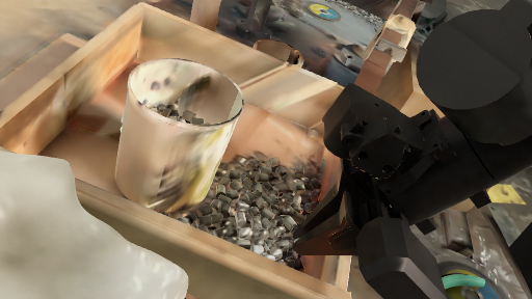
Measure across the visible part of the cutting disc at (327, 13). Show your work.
Real size ≈ 7.0 cm
Opposite edges: (306, 6), (340, 17)
Apparent size = √((340 − 306)² + (17 − 6)²) = 36 px
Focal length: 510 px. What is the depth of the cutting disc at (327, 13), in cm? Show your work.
Distance from the camera = focal length × real size ÷ apparent size = 510 × 7.0 ÷ 36 = 99.2 cm
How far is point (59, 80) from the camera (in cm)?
46.1
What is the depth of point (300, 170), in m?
0.556
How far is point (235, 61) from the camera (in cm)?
61.9
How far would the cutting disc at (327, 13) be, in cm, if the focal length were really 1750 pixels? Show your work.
Distance from the camera = focal length × real size ÷ apparent size = 1750 × 7.0 ÷ 36 = 340.3 cm
